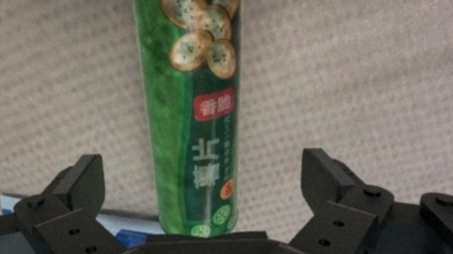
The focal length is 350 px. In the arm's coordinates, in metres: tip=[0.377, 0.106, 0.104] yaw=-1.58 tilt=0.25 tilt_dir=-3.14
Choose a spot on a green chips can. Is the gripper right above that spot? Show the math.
Green chips can: at (178, 13)
Going straight down, the gripper lands at: (199, 101)
Error right in the picture ≈ -0.009 m
Error up in the picture ≈ 0.053 m
Picture right, in the arm's axes = (cos(yaw), sin(yaw)) = (cos(-1.58), sin(-1.58)) = (-0.009, -1.000)
Picture up, in the arm's axes = (-sin(yaw), cos(yaw)) = (1.000, -0.009)
Move = error right × picture right + error up × picture up = -0.009 × (-0.009, -1.000) + 0.053 × (1.000, -0.009) = (0.053, 0.009) m
Goal = tip + move = (0.377, 0.106) + (0.053, 0.009) = (0.430, 0.115) m
Length of the move = √(0.053² + 0.009²) = 0.054 m
Lined up (within 0.02 m)? 0.054 ≥ 0.02, so no
